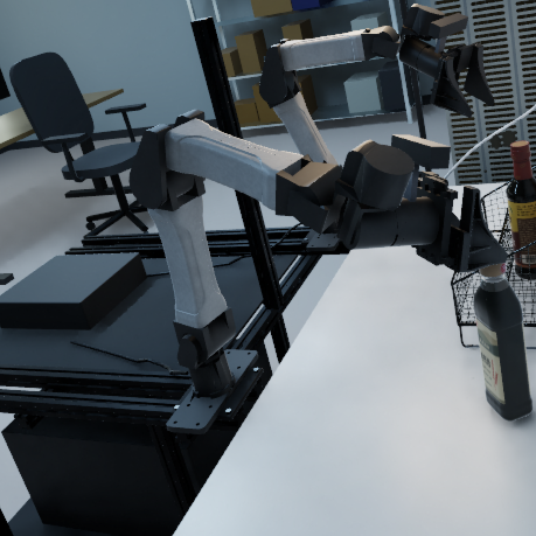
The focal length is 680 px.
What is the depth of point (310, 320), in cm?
130.3
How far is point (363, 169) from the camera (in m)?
0.733
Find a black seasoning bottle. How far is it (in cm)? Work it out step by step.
Pixel: (493, 301)
Endpoints: (480, 351), (525, 344)
Span in the image = √((525 - 480)² + (351 - 344)²) = 46 px
True span ≈ 6.5 cm
Distance = focal length · true span / span in the image = 680 · 6.5 / 46 = 96.1 cm
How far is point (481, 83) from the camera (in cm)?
137.4
